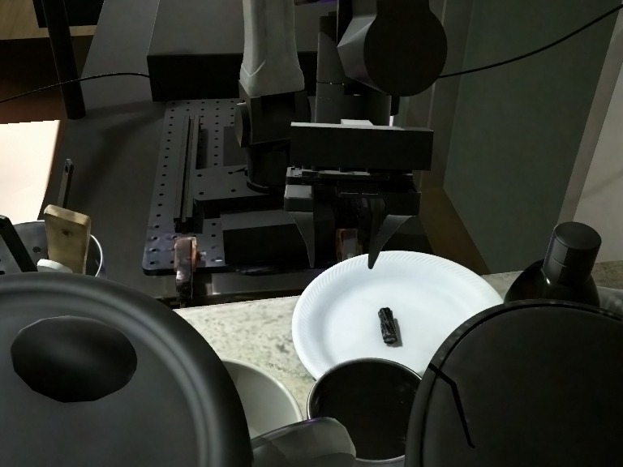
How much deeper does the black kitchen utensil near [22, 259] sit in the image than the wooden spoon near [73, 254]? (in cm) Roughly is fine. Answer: 8 cm
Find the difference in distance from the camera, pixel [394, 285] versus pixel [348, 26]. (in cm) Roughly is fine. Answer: 30 cm
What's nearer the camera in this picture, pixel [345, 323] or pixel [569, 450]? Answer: pixel [569, 450]
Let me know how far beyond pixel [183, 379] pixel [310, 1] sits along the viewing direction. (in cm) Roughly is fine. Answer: 26 cm
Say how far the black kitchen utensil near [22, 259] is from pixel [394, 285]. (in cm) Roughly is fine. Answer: 39 cm
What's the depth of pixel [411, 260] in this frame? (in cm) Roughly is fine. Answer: 78 cm
